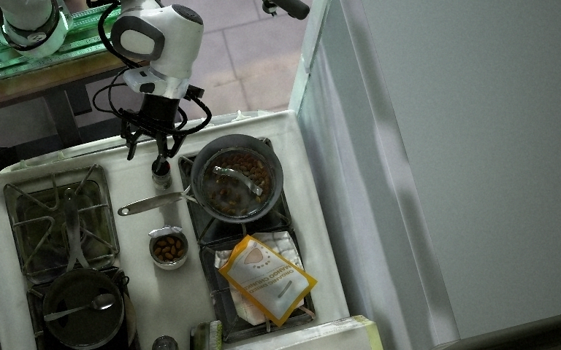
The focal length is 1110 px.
Camera-to-grey frying pan @ <201, 156> range? Estimated at 2.49 meters.
Roughly how far is the surface at <466, 296> from the utensil @ <101, 301> in the actual scene? Estimated: 0.87 meters.
If I'm looking through this camera, how far away is the black pot @ <92, 329>? 2.39 meters from the camera.
Camera-to-utensil @ <101, 301> range? 2.40 meters.
At what distance from the camera does the grate @ <12, 184> appear? 2.47 meters from the camera.
What distance is the clear glass lid @ <242, 185> from the camera at? 2.48 meters.
How much distance separates the camera from the surface at <75, 33>? About 2.81 meters from the camera.
